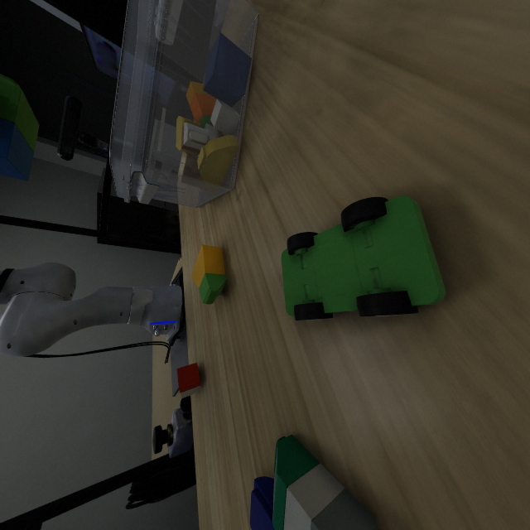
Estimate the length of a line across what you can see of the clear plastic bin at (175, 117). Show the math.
Physical span: about 16.5 cm
Opposite edges: (115, 92), (245, 109)
Span in the image = sqrt((245 - 115)^2 + (109 - 92)^2) = 131 px
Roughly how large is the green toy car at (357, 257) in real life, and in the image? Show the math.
Physical span: about 9.5 cm
Opposite edges: (281, 265), (433, 251)
Span in the image = sqrt((433 - 281)^2 + (265 - 251)^2) = 153 px
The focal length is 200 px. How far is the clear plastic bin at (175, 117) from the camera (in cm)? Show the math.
Depth = focal length * physical span / span in the image = 200 * 16.5 / 131 = 25.2 cm
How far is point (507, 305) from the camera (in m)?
0.081
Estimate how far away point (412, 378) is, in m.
0.104
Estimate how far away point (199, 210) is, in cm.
45.1
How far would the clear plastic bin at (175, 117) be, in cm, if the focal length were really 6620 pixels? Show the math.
Depth = focal length * physical span / span in the image = 6620 * 16.5 / 131 = 833.8 cm
